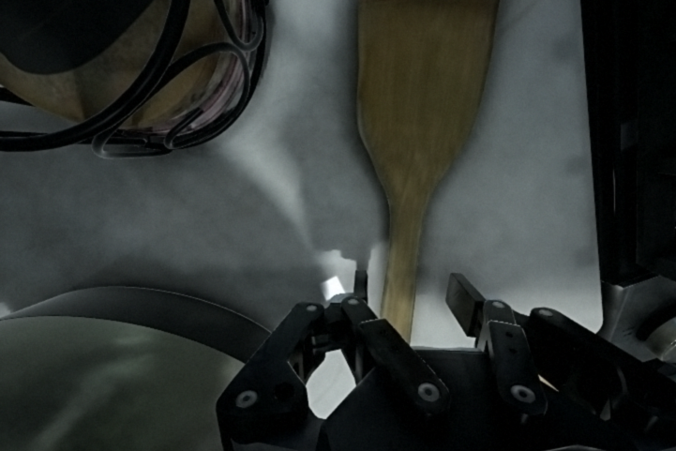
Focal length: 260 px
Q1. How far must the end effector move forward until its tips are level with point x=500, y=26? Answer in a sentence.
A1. The forward distance from the fingertips along the gripper's axis to point x=500, y=26 is 0.009 meters.

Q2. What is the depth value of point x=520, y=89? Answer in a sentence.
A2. The z-distance from the camera to point x=520, y=89 is 0.140 meters.

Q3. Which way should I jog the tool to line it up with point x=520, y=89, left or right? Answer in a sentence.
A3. With respect to the fingers, point x=520, y=89 is located on the right.

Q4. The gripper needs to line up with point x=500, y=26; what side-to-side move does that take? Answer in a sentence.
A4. For the fingers to line up with point x=500, y=26, the hand should shift 0.039 meters to the right.

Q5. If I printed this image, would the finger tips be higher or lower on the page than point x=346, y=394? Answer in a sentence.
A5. The finger tips are higher in the image.

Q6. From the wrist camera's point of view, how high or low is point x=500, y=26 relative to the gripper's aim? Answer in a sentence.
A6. Aligning the fingers with point x=500, y=26, as seen in the wrist camera, takes a vertical move of 0.135 meters up.

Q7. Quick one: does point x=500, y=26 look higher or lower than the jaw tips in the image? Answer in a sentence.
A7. In the image, point x=500, y=26 appears higher than the jaw tips.

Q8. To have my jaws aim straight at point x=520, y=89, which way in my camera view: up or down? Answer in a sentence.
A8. For the fingers to point right at point x=520, y=89, the wrist-cam view says move up.

